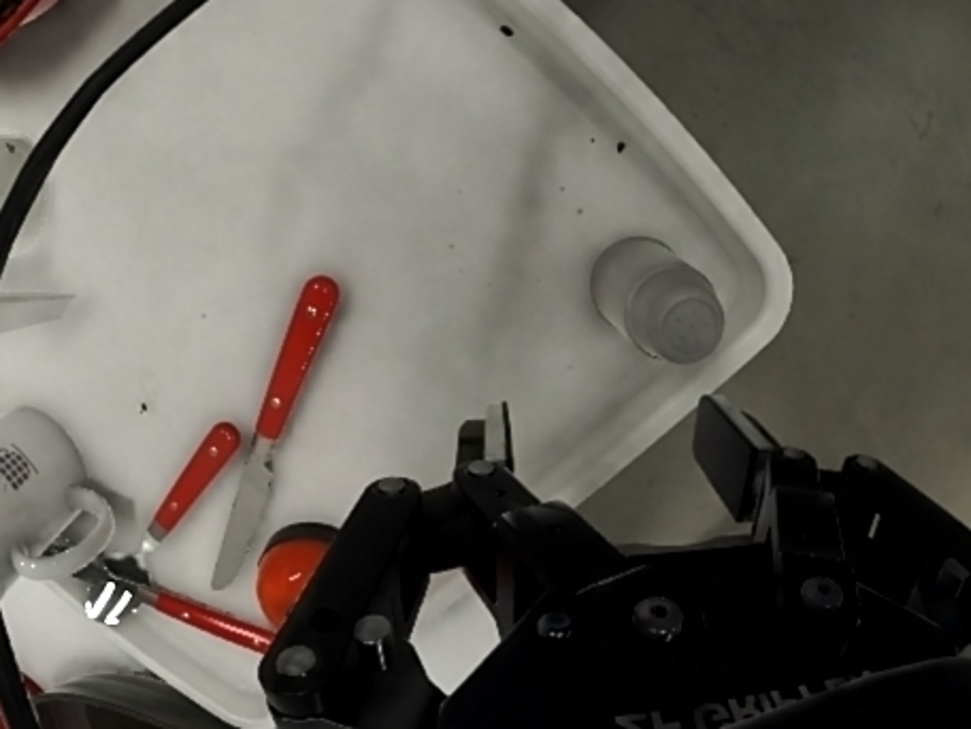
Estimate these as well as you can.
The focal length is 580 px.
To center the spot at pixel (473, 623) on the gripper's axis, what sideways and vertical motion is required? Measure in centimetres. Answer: Left by 4.1 cm, then down by 18.3 cm
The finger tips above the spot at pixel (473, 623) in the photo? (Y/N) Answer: Y
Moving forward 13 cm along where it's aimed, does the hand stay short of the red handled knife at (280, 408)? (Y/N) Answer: N
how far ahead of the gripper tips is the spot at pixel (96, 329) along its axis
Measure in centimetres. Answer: About 10.1 cm
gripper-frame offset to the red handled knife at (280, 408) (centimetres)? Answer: Left by 13.2 cm, then down by 3.3 cm, then forward by 9.0 cm
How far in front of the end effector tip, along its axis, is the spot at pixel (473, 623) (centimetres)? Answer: About 10.3 cm
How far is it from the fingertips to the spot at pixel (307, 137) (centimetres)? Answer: About 17.4 cm
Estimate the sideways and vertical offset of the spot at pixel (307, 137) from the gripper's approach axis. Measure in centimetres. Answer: Left by 11.1 cm, then up by 9.1 cm
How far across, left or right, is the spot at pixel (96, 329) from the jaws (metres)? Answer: Left by 0.240 m
